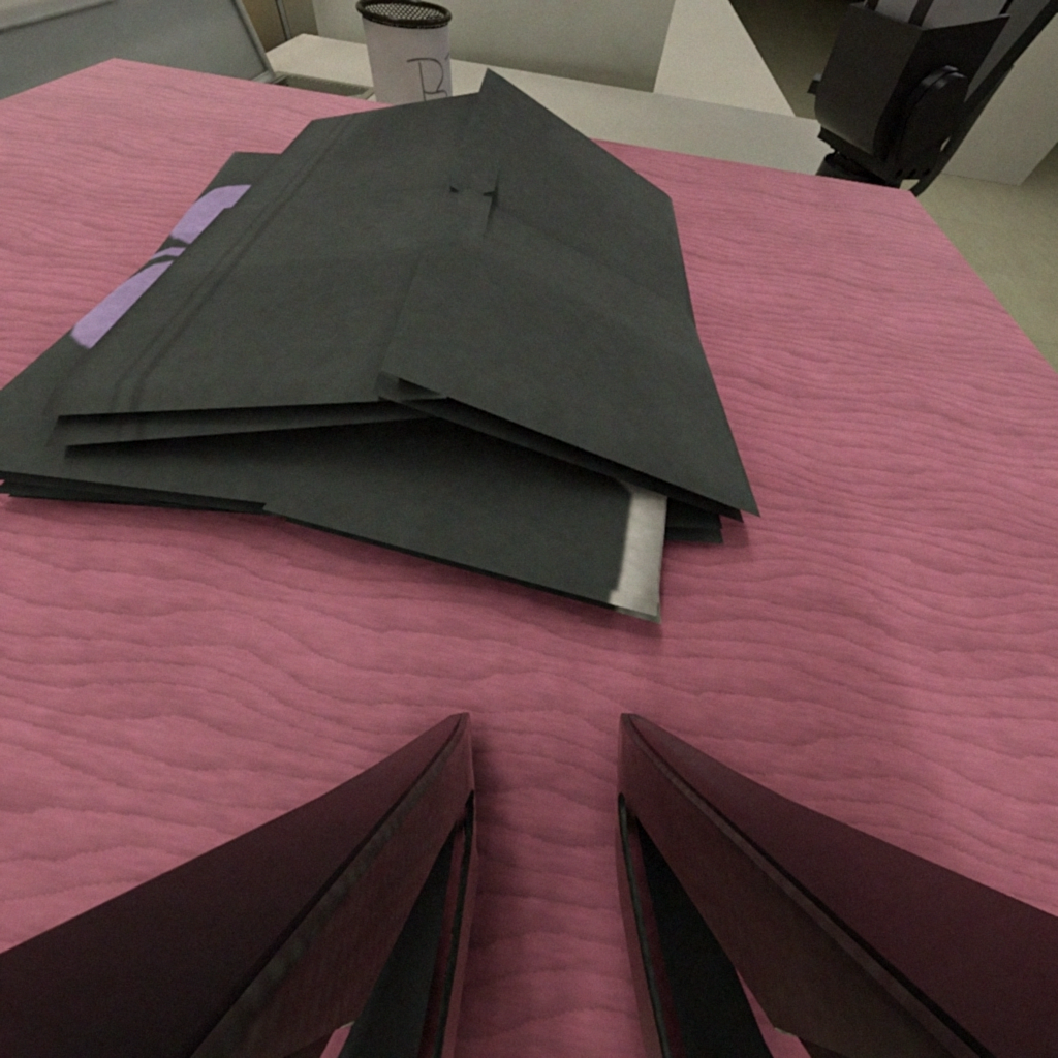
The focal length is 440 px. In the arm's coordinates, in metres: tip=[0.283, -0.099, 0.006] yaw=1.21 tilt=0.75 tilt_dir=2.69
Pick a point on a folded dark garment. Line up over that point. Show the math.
Folded dark garment: at (443, 362)
Spot straight below the gripper: (537, 755)
Error right in the image: about -0.020 m
Error up in the image: about 0.055 m
Image right, in the arm's axes = (cos(yaw), sin(yaw)) = (cos(1.21), sin(1.21)) = (0.353, 0.936)
Image up, in the arm's axes = (-sin(yaw), cos(yaw)) = (-0.936, 0.353)
Move = error right * image right + error up * image up = -0.020 * (0.353, 0.936) + 0.055 * (-0.936, 0.353) = (-0.059, 0.001) m
Goal = tip + move = (0.283, -0.099) + (-0.059, 0.001) = (0.224, -0.098) m
Distance to move = sqrt((-0.059)^2 + 0.001^2) = 0.059 m
Lined up before the move (within 0.02 m)? 0.059 >= 0.02, so no
